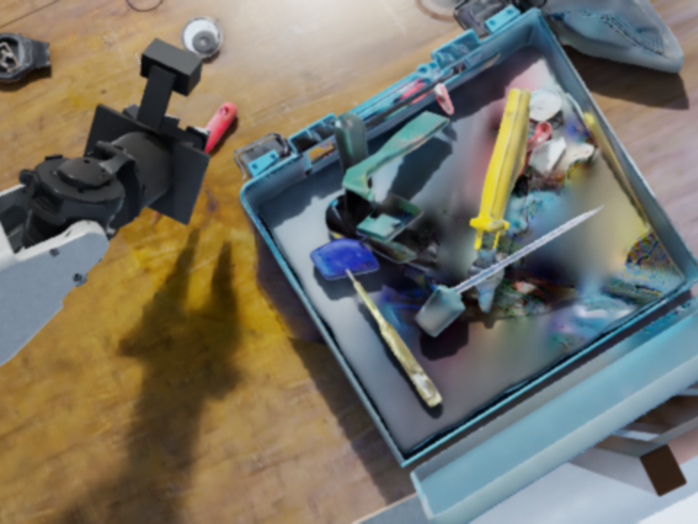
Looking through the camera, the round disc located at (204,35) is about 125 cm away.
In this image, the depth of the black wristwatch located at (23,45) is roughly 125 cm.
The image puts the yellow screwdriver located at (413,367) at a depth of 114 cm.
The round disc located at (204,35) and the yellow screwdriver located at (413,367) sit about 39 cm from each other.
The depth of the blue rounded block located at (336,255) is 115 cm.
